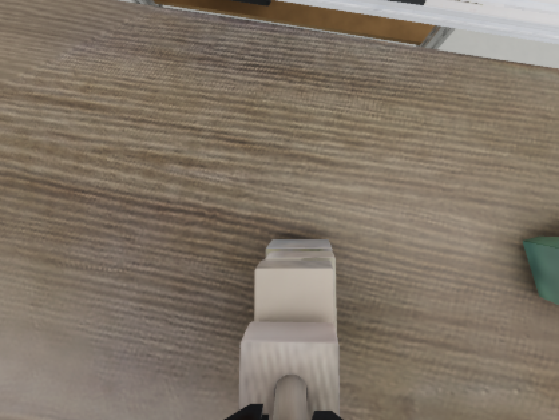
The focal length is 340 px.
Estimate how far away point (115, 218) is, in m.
0.18
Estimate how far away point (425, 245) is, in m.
0.18
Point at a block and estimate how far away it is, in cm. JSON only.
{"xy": [310, 293], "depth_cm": 12.1}
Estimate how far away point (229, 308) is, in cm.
18.0
